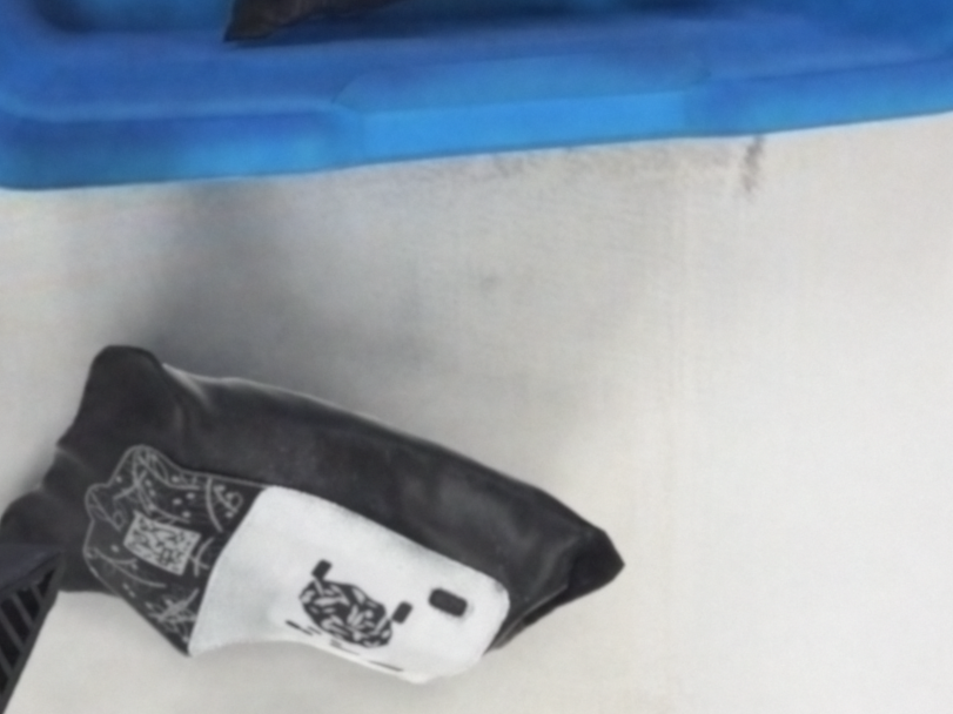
Viewed through the wrist-mounted camera, the black packet at 424,547 is displaced vertically from the gripper's boresight by 7 cm down.
Compared with the jaws, the black packet at 424,547 is off to the right.
Depth-wise, along the approach, the black packet at 424,547 lies in front of the fingers by 10 cm.
Depth-wise, along the approach, the point at 105,91 lies in front of the fingers by 5 cm.
